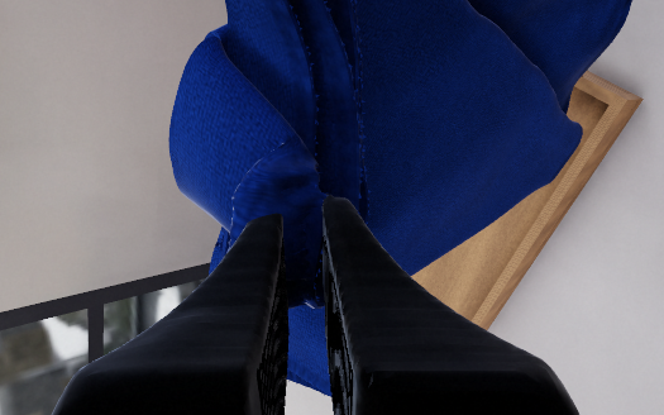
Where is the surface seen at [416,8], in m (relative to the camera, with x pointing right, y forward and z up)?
(0.027, 0.158, 0.064)

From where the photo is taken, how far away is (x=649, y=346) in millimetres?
379

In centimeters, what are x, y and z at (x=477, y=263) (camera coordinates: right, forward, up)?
(13.3, 47.4, -5.1)

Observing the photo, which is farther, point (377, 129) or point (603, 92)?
point (603, 92)

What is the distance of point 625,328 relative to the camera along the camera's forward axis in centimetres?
39.0

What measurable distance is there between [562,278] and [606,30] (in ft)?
0.736

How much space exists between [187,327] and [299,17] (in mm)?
82

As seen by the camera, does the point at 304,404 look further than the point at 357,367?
Yes

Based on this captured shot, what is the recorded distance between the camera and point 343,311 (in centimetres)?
7.3

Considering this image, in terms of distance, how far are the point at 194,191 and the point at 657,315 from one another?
36.4cm

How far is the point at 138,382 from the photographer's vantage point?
5.0 centimetres

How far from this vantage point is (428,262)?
28.0 cm

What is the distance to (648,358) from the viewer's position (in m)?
0.381

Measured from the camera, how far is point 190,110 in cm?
12.7

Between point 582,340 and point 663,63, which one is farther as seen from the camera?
point 582,340

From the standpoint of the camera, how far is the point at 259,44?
12.7 cm

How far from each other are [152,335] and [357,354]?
0.025 metres
